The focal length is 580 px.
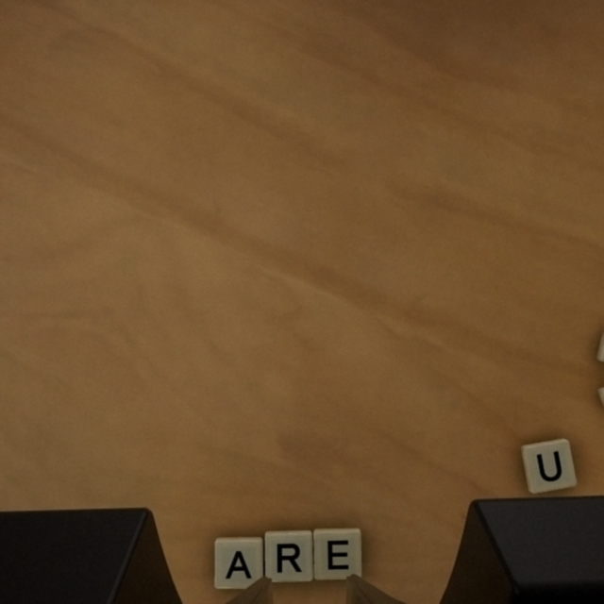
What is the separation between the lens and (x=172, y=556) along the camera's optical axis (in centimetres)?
23.0

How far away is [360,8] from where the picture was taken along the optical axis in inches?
9.66

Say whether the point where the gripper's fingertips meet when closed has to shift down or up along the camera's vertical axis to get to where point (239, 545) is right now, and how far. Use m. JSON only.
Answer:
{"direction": "down", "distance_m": 0.020}

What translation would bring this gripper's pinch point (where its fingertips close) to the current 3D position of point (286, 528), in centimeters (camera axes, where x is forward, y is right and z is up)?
(8.1, -0.8, -1.6)

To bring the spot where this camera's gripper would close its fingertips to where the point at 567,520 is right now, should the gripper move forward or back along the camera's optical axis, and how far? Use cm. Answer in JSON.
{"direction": "back", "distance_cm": 10.3}

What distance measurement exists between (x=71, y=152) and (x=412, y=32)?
0.15 meters

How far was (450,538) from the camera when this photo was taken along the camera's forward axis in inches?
9.16

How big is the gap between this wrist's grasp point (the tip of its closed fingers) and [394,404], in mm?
98

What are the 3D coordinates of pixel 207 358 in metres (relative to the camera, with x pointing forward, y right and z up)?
(0.235, -0.039, -0.023)

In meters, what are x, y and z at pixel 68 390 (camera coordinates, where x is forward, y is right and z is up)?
(0.233, -0.094, -0.036)

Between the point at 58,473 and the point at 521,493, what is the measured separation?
0.19 metres

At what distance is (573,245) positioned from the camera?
0.791ft

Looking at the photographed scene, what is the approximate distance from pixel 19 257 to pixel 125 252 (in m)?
0.04

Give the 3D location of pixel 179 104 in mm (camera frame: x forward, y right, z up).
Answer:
(241, -51, 82)

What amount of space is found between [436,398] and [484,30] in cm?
15.7

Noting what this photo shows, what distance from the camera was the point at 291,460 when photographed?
0.23 meters

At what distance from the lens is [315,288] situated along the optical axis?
0.24 meters

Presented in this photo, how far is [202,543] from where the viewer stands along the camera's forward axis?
230 millimetres

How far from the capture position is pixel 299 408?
23.5 centimetres

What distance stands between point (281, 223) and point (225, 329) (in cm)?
5.0

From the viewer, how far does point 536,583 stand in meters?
0.04

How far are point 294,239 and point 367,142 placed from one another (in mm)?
51
